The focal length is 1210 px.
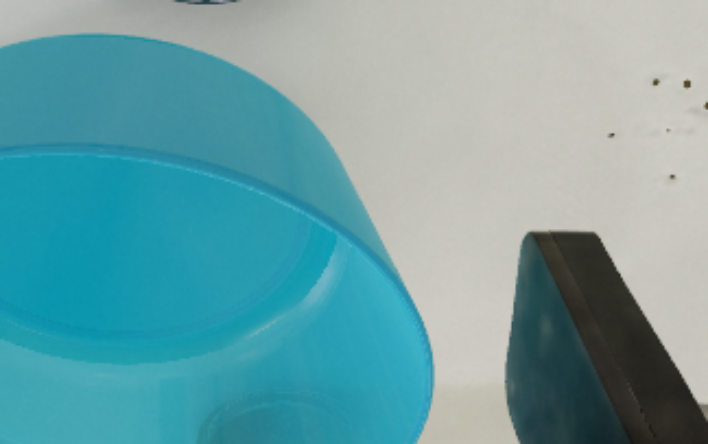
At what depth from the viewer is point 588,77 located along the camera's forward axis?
233 millimetres

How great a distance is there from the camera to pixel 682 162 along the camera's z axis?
250 mm

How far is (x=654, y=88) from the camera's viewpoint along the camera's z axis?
23.6 cm

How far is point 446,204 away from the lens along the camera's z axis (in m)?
0.253

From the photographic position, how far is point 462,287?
27.1 cm

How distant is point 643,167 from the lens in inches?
9.83

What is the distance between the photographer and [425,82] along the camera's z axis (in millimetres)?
230

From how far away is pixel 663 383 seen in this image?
10.1cm

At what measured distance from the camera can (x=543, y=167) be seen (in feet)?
0.812
